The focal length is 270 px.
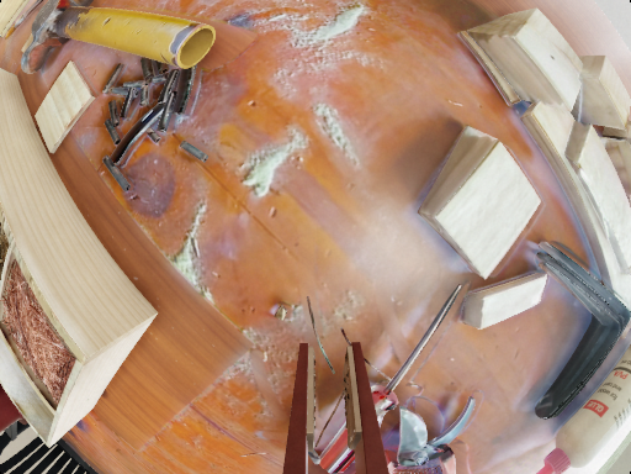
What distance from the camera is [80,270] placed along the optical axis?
0.101m

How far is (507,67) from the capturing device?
0.386ft

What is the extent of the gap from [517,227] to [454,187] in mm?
45

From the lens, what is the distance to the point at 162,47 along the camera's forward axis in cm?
10.1

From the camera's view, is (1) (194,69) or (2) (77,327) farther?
(1) (194,69)

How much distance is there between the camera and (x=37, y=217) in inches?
3.56

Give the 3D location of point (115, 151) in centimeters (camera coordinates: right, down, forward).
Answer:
(-11.8, -5.0, 12.3)

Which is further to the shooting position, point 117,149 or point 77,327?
point 117,149

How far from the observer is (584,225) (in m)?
0.127

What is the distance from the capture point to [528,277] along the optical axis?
0.131 m

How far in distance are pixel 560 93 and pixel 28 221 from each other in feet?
1.011

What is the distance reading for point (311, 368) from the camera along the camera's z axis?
0.311 ft

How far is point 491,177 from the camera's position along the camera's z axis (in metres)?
0.115

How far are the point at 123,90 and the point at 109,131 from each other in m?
0.027

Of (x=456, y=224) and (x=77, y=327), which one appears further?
(x=456, y=224)

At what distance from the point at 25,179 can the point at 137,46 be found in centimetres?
10.5

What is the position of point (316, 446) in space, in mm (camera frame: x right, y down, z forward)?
(0, 134, 138)

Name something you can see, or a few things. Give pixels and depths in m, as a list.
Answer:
- long wood board (549,127): 0.114 m
- hammer (112,26): 0.096 m
- angle bracket (573,277): 0.118 m
- wooden compartment box (85,316): 0.086 m
- light wood block (493,188): 0.116 m
- red handled screwdriver (385,398): 0.121 m
